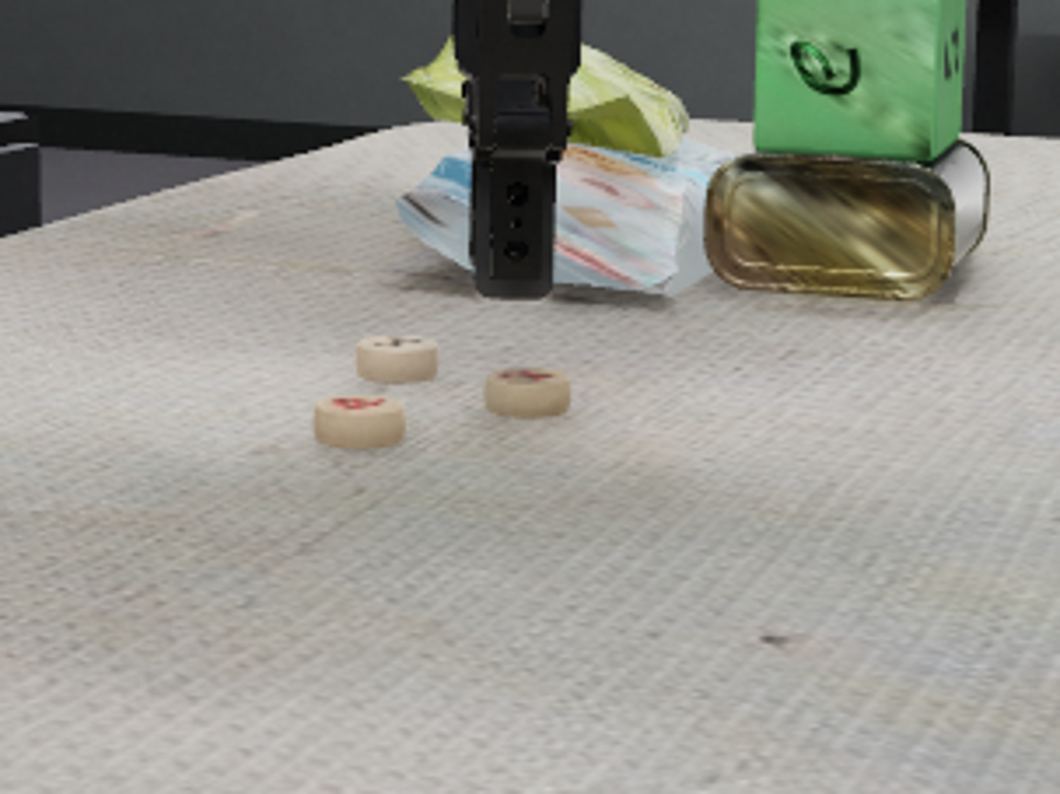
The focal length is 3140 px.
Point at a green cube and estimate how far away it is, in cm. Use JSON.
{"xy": [848, 54], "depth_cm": 111.0}
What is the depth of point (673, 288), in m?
1.106
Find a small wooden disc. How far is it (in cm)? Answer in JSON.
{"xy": [533, 386], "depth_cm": 89.5}
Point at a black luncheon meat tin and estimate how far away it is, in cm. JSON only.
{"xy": [788, 239], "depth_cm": 112.0}
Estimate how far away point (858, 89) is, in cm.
111.1
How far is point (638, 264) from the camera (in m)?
1.091
